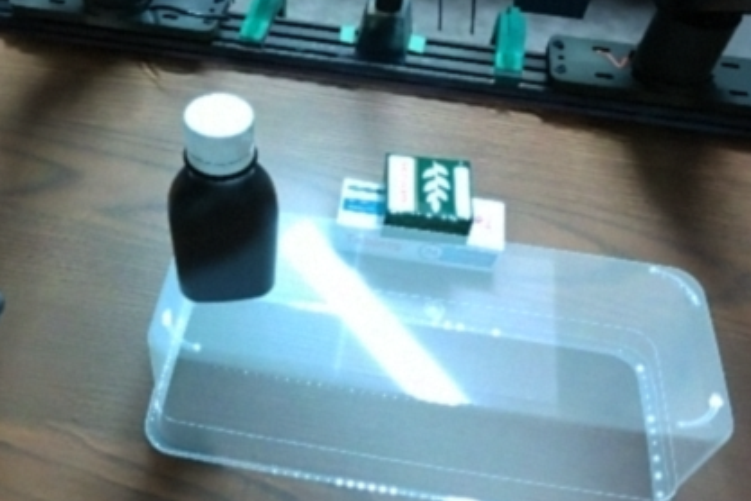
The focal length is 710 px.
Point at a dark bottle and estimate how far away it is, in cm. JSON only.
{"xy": [224, 213], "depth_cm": 31.9}
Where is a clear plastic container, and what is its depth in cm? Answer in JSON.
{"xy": [570, 363], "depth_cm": 36.2}
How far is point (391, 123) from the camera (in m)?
0.623
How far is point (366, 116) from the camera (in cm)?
62.9
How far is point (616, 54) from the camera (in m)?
0.629
